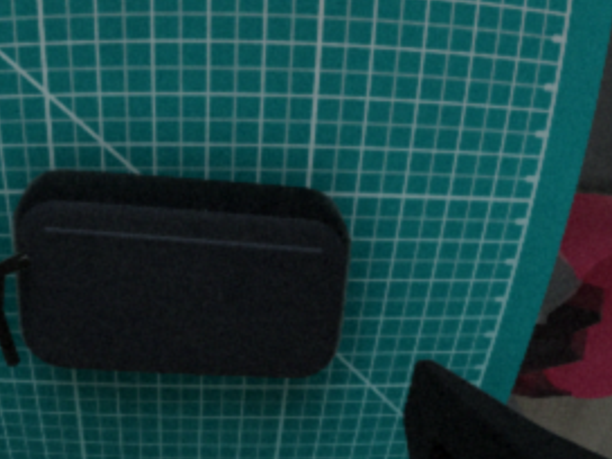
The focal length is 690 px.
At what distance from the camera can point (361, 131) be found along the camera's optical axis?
0.134m

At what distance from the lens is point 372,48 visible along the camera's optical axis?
4.97 inches

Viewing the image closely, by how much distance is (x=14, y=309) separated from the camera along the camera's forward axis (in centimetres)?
14.2

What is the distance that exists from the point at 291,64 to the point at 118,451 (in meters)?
0.106

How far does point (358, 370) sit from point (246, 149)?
0.062 metres

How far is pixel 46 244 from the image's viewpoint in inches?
4.69

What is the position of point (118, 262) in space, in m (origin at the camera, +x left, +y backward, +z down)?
(0.034, -0.123, 0.006)

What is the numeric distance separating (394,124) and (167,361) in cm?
6.5

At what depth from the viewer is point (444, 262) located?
0.151m

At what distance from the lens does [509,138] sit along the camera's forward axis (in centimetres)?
13.9

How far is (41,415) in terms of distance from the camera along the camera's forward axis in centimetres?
15.8

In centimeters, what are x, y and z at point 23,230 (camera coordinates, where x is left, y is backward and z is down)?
(5.1, -11.8, 0.0)

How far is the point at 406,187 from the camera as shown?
0.141 metres

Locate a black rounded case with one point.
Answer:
[147,282]

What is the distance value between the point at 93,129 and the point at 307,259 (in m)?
0.047
